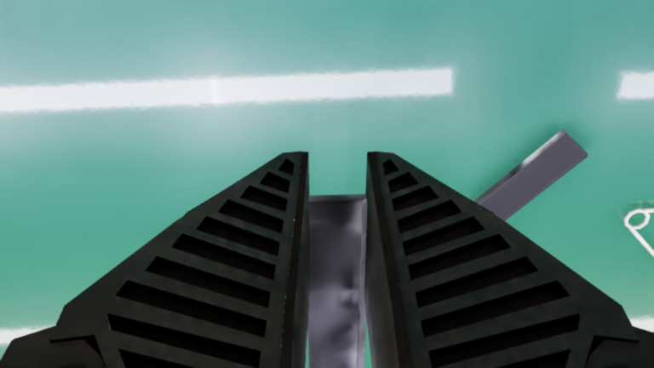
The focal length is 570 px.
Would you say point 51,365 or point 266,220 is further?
point 266,220

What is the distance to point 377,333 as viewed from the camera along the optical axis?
80 millimetres

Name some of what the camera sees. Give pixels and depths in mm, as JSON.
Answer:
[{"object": "dark rectangular bar", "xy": [524, 176], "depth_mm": 135}, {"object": "wire spring", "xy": [647, 212], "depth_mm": 142}]

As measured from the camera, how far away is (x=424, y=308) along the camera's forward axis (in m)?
0.063

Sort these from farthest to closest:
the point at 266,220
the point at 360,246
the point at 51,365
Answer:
the point at 360,246 → the point at 266,220 → the point at 51,365

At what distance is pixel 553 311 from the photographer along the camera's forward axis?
6.3cm

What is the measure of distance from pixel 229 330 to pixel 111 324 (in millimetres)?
14

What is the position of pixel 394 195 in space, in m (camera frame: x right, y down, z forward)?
(0.010, 0.002, 0.083)

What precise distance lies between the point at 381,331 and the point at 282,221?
0.020 m

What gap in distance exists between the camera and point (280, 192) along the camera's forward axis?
3.29 inches

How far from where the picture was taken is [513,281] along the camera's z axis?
0.220ft

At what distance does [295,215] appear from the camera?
0.258 feet

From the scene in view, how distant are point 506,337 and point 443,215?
0.023 metres

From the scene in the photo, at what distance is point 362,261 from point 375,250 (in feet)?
0.060

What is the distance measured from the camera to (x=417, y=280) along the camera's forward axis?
67 millimetres

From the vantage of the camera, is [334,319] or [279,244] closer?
[279,244]

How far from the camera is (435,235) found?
76mm

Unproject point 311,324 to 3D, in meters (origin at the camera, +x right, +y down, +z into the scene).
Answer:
(-0.003, 0.026, 0.108)
